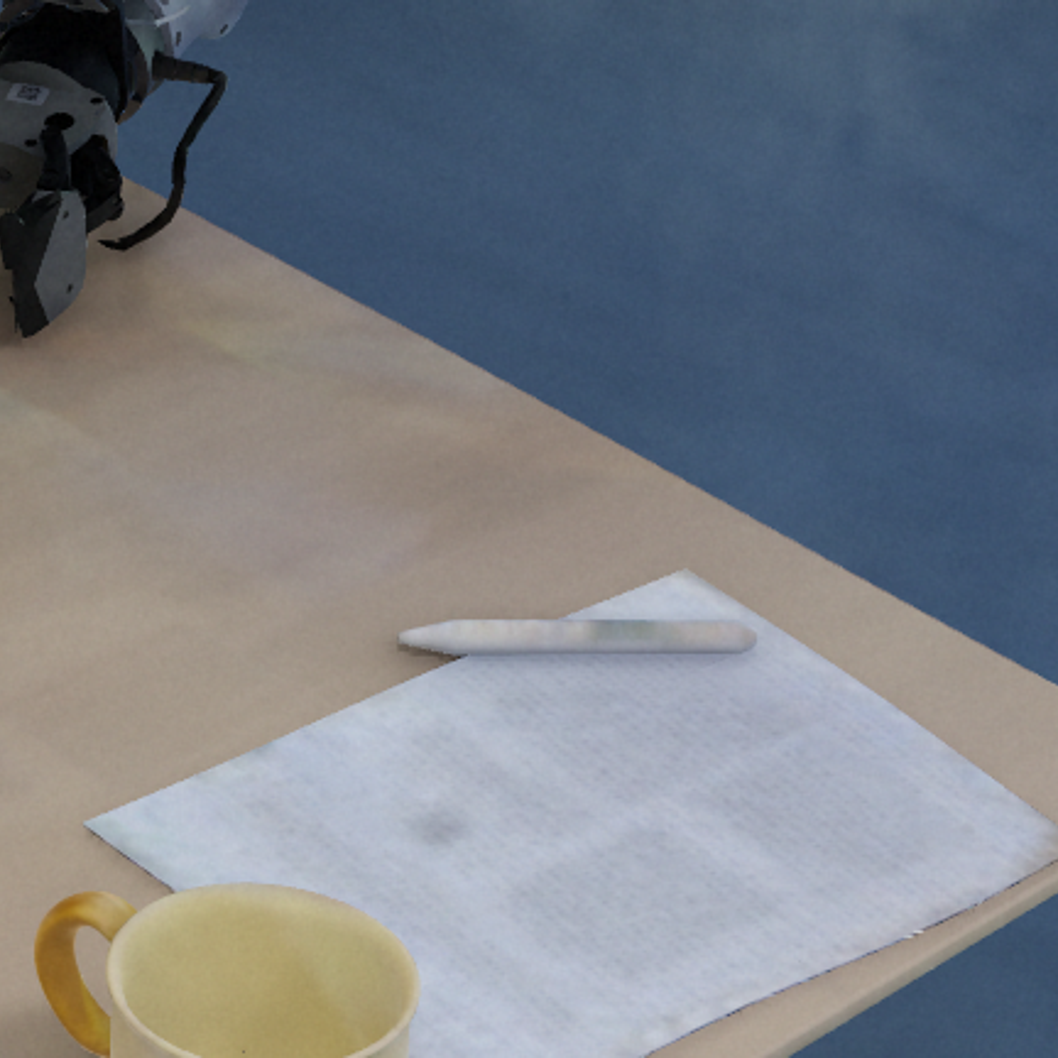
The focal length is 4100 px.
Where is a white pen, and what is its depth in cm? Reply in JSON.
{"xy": [647, 640], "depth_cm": 154.7}
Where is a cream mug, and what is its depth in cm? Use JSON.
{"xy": [209, 993], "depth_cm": 127.7}
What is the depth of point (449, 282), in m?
3.451
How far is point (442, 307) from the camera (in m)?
3.411
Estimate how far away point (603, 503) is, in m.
1.654
